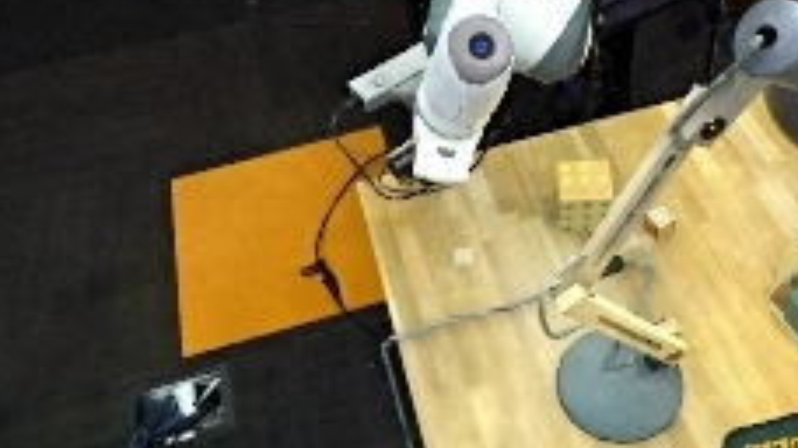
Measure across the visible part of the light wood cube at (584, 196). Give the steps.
Real size ≈ 9.2 cm
Edge pixels: (584, 161), (584, 231)
Size in pixels = 231 - 161 = 70 px
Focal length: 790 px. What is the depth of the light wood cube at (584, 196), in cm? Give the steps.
Distance = focal length * real size / size in pixels = 790 * 9.2 / 70 = 103.8 cm
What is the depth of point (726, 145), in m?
1.150
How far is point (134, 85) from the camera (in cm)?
244.4
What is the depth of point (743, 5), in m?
2.430
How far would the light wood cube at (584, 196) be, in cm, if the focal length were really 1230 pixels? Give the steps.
Distance = focal length * real size / size in pixels = 1230 * 9.2 / 70 = 161.7 cm
